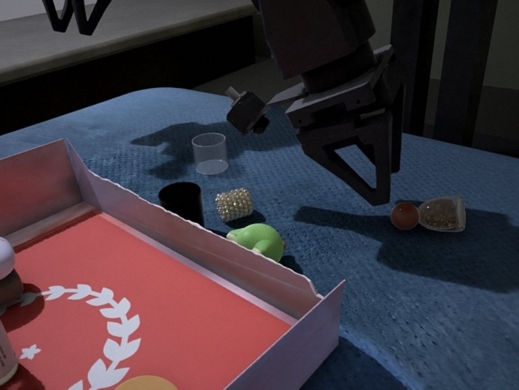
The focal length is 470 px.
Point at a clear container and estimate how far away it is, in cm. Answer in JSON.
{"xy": [215, 152], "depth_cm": 50.0}
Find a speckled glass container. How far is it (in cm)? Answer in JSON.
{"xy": [454, 218], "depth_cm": 37.9}
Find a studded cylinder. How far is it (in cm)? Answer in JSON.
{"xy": [226, 204], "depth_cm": 41.5}
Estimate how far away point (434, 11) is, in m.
0.81
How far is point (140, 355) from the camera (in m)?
0.30
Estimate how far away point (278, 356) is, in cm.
23.2
